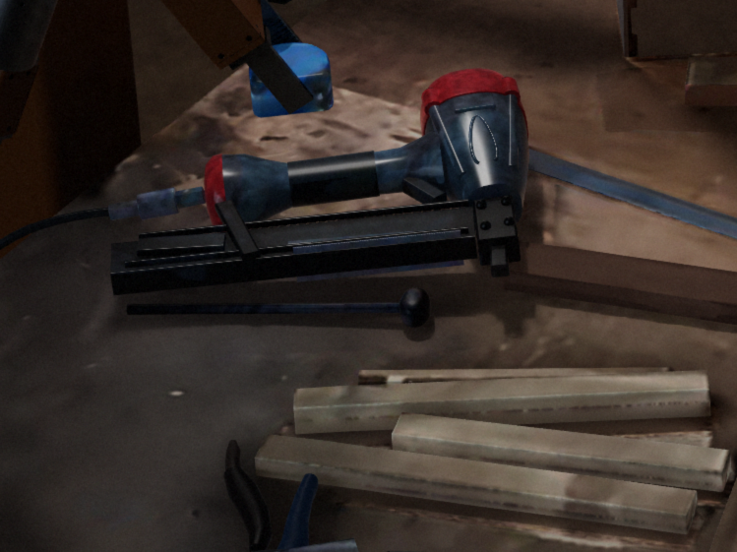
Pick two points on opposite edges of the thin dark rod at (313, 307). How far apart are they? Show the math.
True span ≈ 25.7 cm
Edges: (127, 307), (430, 307)
Span in the image = 430 - 127 = 303 px
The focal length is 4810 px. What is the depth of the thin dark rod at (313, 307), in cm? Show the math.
Depth = focal length · true span / span in the image = 4810 · 25.7 / 303 = 408.0 cm
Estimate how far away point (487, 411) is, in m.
3.856
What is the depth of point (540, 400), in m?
3.853
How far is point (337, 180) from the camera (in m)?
4.098
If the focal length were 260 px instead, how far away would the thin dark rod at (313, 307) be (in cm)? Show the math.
Depth = focal length · true span / span in the image = 260 · 25.7 / 303 = 22.1 cm
